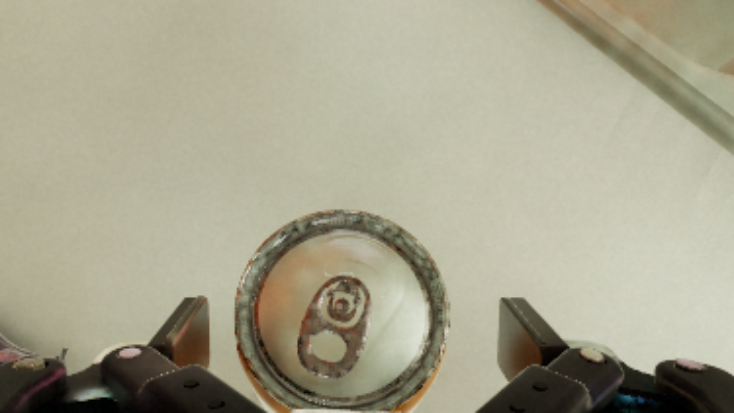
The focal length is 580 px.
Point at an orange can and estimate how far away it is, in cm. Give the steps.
Pixel: (370, 337)
Opposite edges: (235, 315), (449, 308)
Size in the image = sqrt((449 - 235)^2 + (315 - 308)^2) = 214 px
Actual size: about 5.4 cm
Distance = focal length * actual size / size in the image = 580 * 5.4 / 214 = 14.6 cm
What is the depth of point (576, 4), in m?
0.346
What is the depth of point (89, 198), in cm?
27.5
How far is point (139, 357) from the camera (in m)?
0.124
